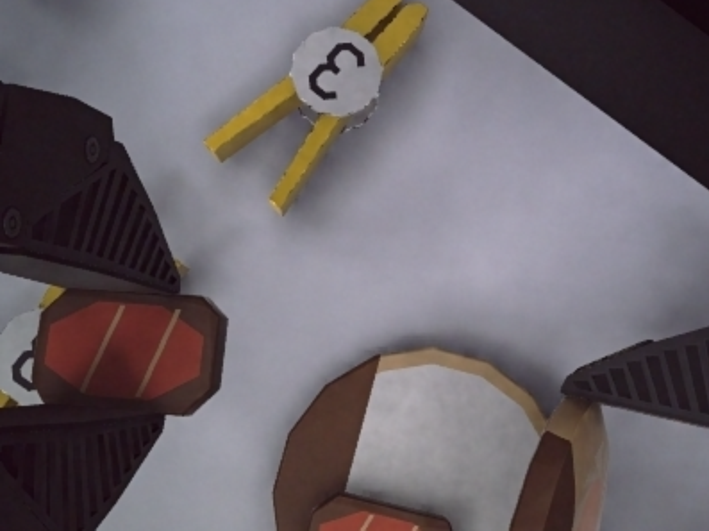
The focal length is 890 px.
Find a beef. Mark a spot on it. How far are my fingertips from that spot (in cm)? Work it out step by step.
Where the fingertips would meet: at (114, 349), depth ≈ 20.2 cm
Beef: at (79, 365), depth ≈ 19.9 cm
Ahead = object depth - fingertip depth = 19.9 - 20.2 = -0.3 cm
Right of the fingertips ≈ -0.7 cm
Down from the fingertips ≈ 0.3 cm
Total distance = √(ahead² + right² + down²) = √((-0.3)² + (-0.7)² + 0.3²) = 0.8 cm
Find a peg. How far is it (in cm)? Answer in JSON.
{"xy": [338, 79], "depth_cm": 25.6}
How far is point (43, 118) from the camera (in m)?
0.144
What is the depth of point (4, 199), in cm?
13.4
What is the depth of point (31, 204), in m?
0.142
